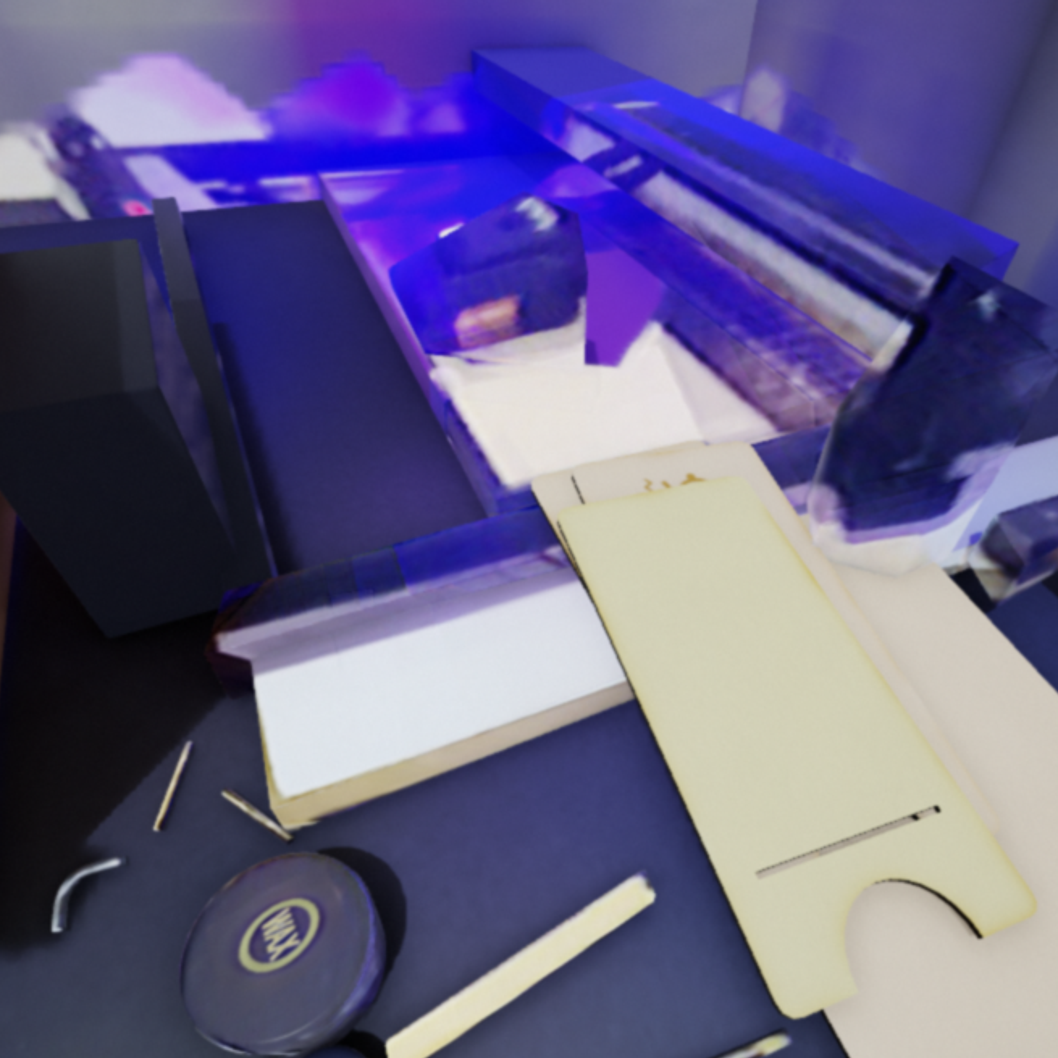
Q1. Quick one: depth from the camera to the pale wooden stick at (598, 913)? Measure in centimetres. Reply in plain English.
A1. The camera is 22.4 cm from the pale wooden stick at (598, 913).

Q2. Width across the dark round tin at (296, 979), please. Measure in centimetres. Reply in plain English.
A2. Maybe 5.6 cm.

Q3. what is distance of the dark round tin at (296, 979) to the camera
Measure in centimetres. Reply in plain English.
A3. It's 18.8 cm away.

